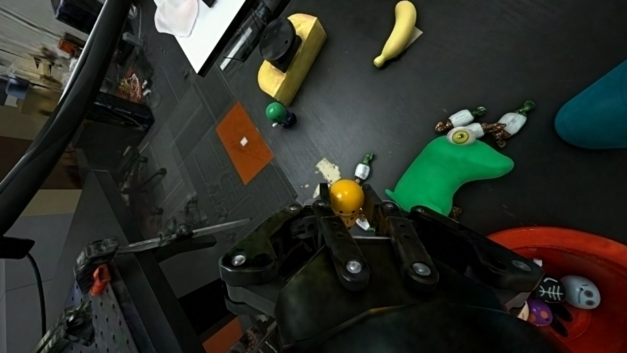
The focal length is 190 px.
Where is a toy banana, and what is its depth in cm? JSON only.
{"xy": [403, 24], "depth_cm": 26.7}
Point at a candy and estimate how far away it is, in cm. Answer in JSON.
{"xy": [476, 128], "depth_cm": 23.3}
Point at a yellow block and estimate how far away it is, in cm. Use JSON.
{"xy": [288, 48], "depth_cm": 29.0}
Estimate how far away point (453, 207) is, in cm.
24.4
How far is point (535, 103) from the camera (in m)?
0.22
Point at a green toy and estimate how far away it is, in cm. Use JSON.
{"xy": [446, 167], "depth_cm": 21.2}
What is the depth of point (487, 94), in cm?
24.2
